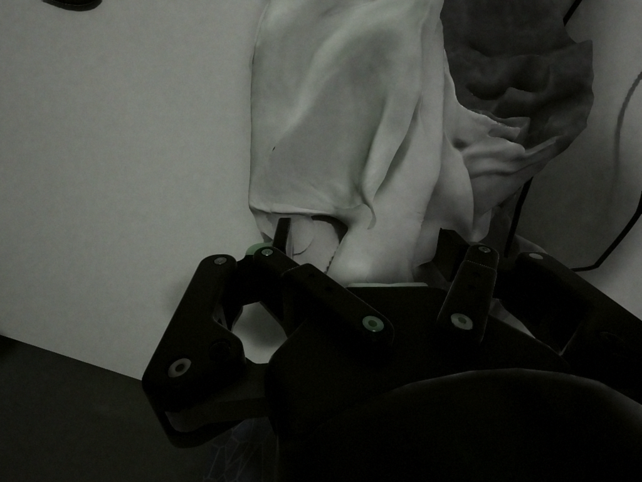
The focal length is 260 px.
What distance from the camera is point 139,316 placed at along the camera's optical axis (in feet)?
0.917

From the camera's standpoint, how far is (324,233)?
0.516ft

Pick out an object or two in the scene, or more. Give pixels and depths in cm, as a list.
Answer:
- black cable (627, 230): 21.9 cm

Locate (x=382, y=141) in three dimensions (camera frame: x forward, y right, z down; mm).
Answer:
(101, 24, -38)

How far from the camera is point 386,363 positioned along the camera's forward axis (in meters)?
0.068

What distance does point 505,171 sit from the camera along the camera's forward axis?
0.419 feet

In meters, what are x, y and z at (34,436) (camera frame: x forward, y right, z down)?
(0.261, -0.284, 0.194)

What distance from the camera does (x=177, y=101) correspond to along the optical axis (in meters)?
0.185

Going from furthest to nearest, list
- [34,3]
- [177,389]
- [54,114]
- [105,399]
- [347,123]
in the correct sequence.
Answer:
[105,399] > [54,114] > [34,3] > [347,123] > [177,389]

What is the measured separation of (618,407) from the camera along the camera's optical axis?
0.035 m

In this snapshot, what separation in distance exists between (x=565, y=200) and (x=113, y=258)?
0.412 meters

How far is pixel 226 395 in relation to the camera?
0.067m

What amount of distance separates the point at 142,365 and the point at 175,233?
0.646 feet

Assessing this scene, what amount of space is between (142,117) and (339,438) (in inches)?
9.12

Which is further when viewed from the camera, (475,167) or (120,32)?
(120,32)

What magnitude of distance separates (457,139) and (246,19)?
0.489ft

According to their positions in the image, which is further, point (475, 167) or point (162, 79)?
point (162, 79)

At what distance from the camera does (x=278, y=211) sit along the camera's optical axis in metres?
0.156
